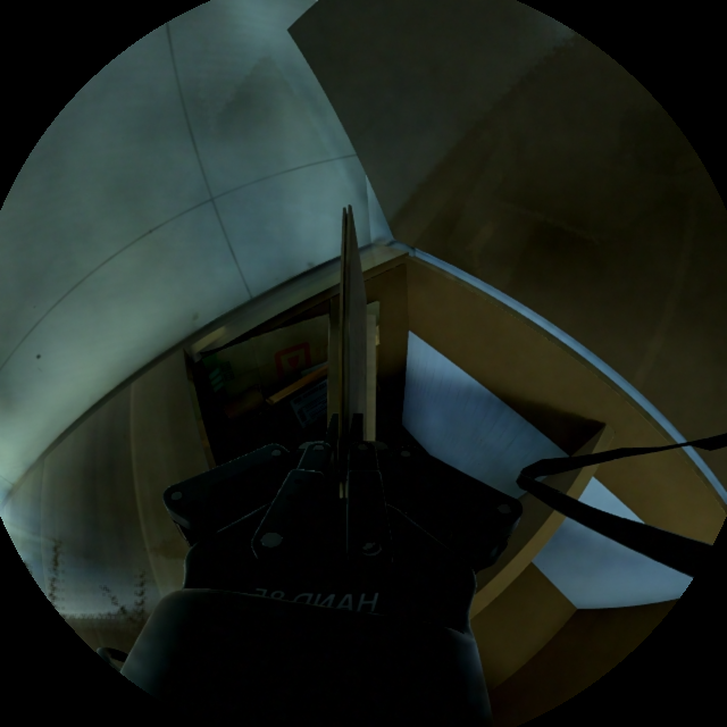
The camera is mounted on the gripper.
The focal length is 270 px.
Q: How far is the brown printed cardboard box at (342, 384) from me, looking through this camera (mm)?
A: Maybe 131 millimeters.
Q: Does the surface at (462, 111) appear deeper in the image than the surface at (556, 446)?
A: No.
Q: depth of the surface at (326, 267)
Answer in mm.
A: Approximately 451 millimeters.
Q: Which one is farther, camera-wise: the surface at (274, 173) or the surface at (533, 115)?
A: The surface at (274, 173).
Q: depth from camera for the surface at (426, 194)
Answer in mm.
A: Approximately 285 millimeters.
Q: Say the depth of the surface at (117, 318). Answer in mm.
A: About 289 millimeters.
Q: Determine the distance from the brown printed cardboard box at (342, 384) to the surface at (117, 318). Answer in mm.
A: About 404 millimeters apart.
Q: How far apart are the surface at (556, 446) and the surface at (426, 194) in real space, point to point (mm)?
A: Roughly 425 millimeters.
